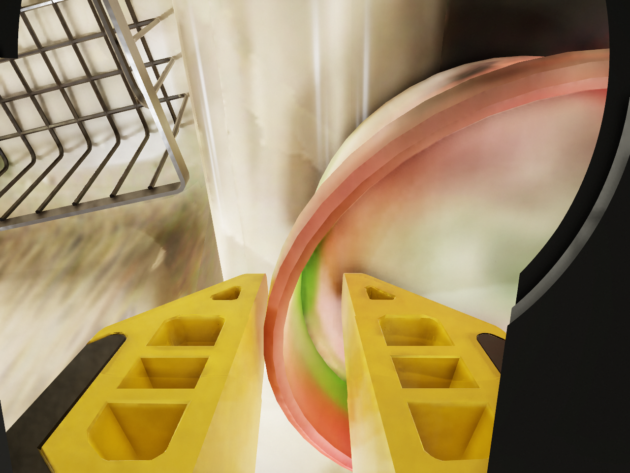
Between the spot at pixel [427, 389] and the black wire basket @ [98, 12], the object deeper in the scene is the black wire basket @ [98, 12].
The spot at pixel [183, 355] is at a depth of 7 centimetres.
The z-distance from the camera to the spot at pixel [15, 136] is 31 centimetres.
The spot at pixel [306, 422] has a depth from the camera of 11 centimetres.
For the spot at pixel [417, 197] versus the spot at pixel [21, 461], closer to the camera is the spot at pixel [21, 461].
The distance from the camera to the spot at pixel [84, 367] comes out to 7 centimetres.
